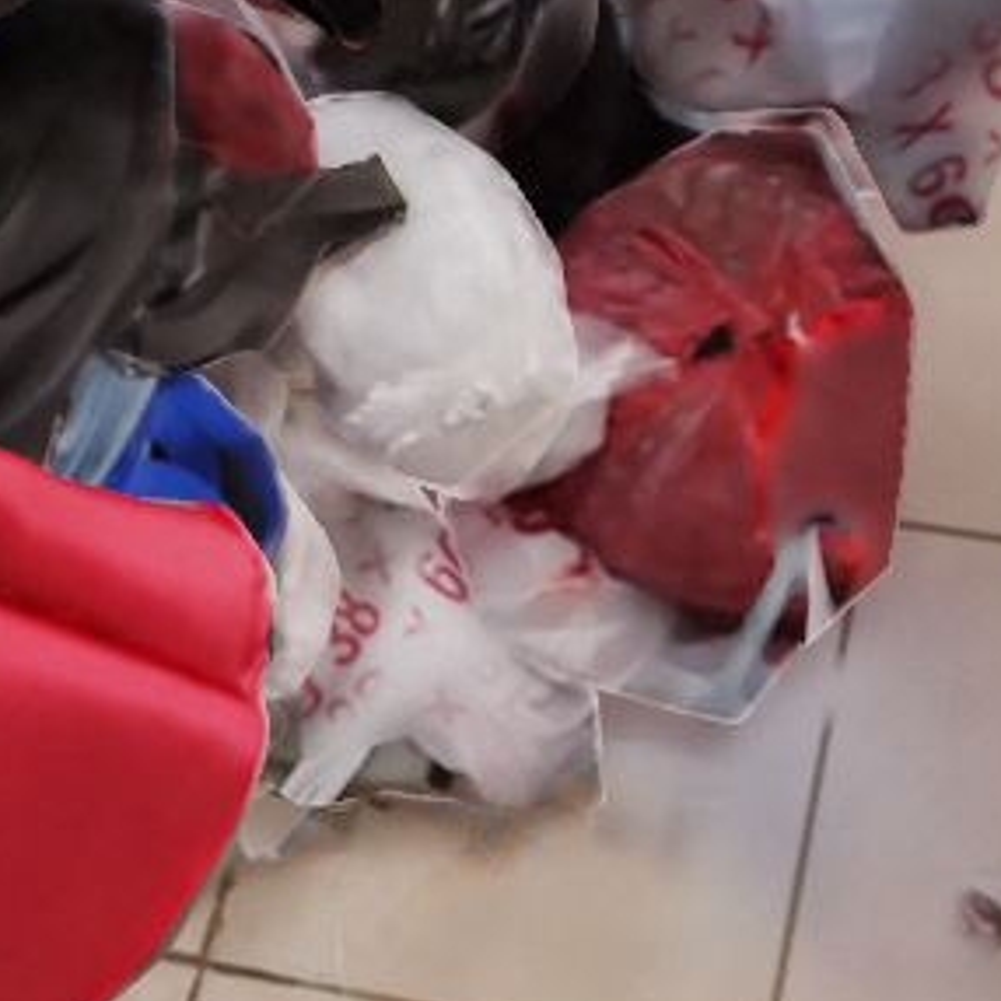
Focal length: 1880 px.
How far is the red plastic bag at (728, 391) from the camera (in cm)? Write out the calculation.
Actual span ≈ 35.3 cm
Opposite edges: (594, 685), (836, 157)
Span in the image = sqrt((836 - 594)^2 + (685 - 157)^2) = 581 px
Distance from the camera = focal length * actual span / span in the image = 1880 * 35.3 / 581 = 114.2 cm
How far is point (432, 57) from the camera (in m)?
1.034
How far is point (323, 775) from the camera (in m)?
1.061
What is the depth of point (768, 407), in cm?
107.0
